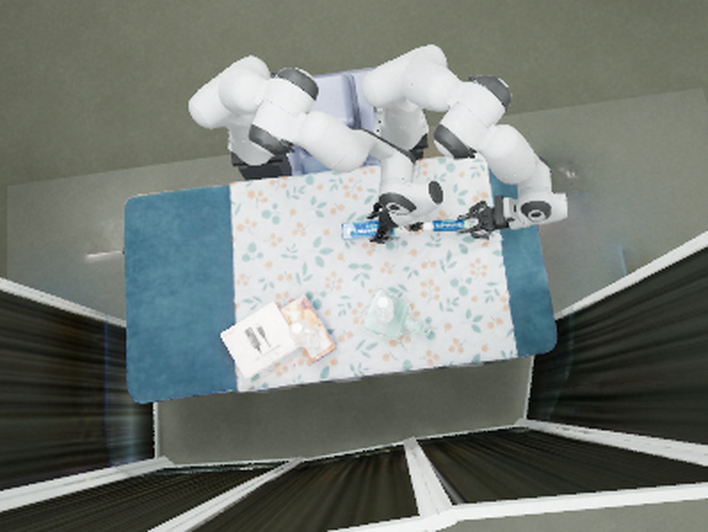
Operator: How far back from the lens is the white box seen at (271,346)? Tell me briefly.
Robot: Depth: 1.78 metres.
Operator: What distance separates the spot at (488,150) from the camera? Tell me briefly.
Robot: Close to 1.37 metres.
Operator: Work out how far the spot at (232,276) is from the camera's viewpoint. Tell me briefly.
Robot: It's about 1.88 metres away.
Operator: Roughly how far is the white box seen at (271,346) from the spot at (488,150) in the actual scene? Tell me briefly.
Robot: roughly 0.89 metres
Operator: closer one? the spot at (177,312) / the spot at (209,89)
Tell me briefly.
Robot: That's the spot at (209,89).
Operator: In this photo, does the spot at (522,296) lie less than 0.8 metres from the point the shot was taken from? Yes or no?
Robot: No.
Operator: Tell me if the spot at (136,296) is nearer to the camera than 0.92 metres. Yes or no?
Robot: No.
